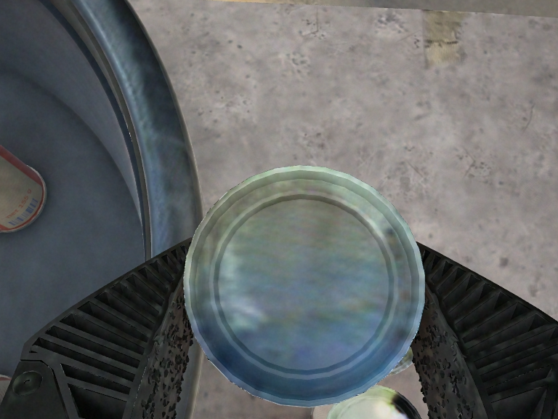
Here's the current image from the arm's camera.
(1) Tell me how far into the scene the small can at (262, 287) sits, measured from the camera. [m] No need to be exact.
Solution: 0.11
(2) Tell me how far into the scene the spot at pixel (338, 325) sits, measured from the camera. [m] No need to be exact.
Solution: 0.11
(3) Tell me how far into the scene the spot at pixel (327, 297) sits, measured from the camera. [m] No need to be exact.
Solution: 0.11
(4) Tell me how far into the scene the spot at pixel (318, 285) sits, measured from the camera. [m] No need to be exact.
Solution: 0.11
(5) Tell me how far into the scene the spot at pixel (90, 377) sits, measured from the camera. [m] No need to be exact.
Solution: 0.10
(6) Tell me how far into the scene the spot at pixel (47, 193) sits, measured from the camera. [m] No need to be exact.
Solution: 0.37
